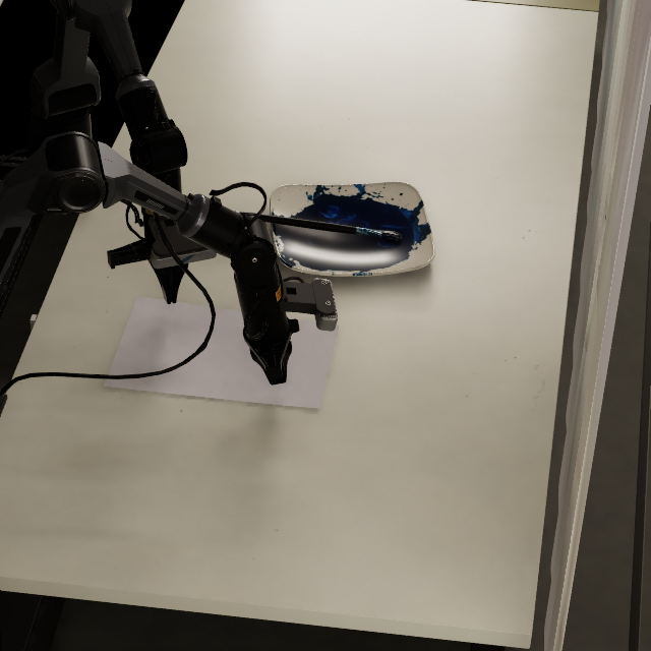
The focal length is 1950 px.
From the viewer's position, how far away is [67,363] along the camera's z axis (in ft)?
8.797

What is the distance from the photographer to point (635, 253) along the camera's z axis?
14.034 feet

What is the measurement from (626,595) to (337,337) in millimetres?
962

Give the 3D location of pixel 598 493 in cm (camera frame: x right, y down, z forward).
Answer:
(51.0, 31.4, 363.9)

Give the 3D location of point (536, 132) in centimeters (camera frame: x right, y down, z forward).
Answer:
(34.9, -31.8, 322.1)

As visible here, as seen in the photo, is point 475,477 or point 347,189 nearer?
point 475,477

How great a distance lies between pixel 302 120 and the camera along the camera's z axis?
322.2 centimetres

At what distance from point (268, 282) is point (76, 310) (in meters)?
0.405

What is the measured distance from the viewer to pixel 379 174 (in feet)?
10.169

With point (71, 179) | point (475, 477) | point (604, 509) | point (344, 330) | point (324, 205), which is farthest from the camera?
point (604, 509)

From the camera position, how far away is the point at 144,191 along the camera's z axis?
93.70 inches

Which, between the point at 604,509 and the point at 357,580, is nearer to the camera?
the point at 357,580

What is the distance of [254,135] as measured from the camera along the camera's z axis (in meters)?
3.178

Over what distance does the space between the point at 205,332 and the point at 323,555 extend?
0.474m

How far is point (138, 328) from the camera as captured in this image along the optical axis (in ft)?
9.017

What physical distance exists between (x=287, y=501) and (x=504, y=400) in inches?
14.35

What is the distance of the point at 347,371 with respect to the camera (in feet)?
8.831
